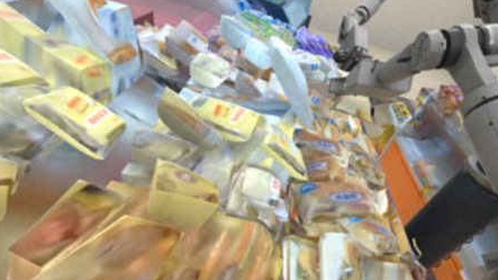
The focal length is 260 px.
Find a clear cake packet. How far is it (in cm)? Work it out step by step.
Location: (327, 195)
Opposite edges: (294, 204), (374, 200)
Size in pixels = sqrt((374 - 294)**2 + (204 - 200)**2) = 80 px
Actual size ~ 14.9 cm
Distance from the camera = focal length * actual size / size in pixels = 260 * 14.9 / 80 = 48.4 cm
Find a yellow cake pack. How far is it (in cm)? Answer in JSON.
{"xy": [229, 122], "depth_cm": 37.3}
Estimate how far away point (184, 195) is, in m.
0.255
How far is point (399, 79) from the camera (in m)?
0.396
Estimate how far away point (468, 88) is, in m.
0.305
